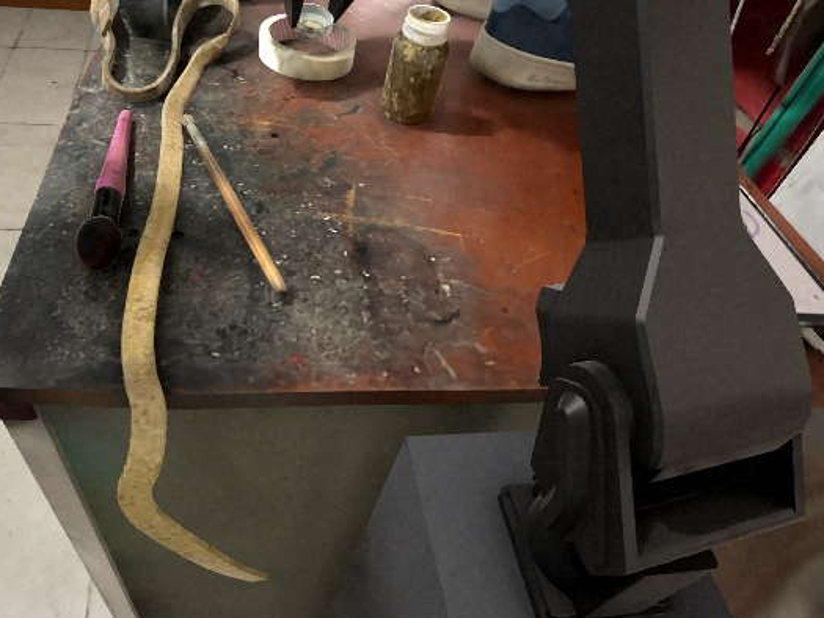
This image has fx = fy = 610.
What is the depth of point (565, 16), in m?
0.565
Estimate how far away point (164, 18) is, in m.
0.568
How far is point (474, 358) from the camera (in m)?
0.372
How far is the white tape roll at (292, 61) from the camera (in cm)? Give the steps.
Real span ≈ 9.1 cm
Opposite edges: (259, 42), (354, 56)
Span in the image = √((354 - 259)² + (56 - 42)²) = 96 px
Depth = focal length · real span / span in the image = 610 · 9.1 / 96 = 57.8 cm
